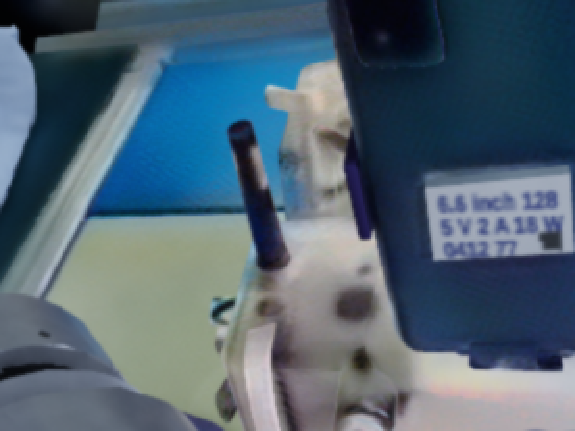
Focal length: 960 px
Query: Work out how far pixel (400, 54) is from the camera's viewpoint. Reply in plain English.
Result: The distance between the lens and pixel (400, 54) is 9.9 in.
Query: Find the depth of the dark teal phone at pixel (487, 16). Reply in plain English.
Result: In this image, the depth of the dark teal phone at pixel (487, 16) is roughly 9.6 in.
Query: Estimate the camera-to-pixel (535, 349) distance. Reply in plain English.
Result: The camera is separated from pixel (535, 349) by 12.3 in.
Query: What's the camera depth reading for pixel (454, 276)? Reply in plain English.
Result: Seen from the camera, pixel (454, 276) lies at a depth of 11.9 in.
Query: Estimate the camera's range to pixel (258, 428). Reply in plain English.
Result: Pixel (258, 428) has a depth from the camera of 14.1 in.
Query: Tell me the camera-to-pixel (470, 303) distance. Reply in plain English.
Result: The camera is separated from pixel (470, 303) by 12.1 in.
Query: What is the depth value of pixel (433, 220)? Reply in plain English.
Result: Pixel (433, 220) lies at roughly 11.2 in from the camera.
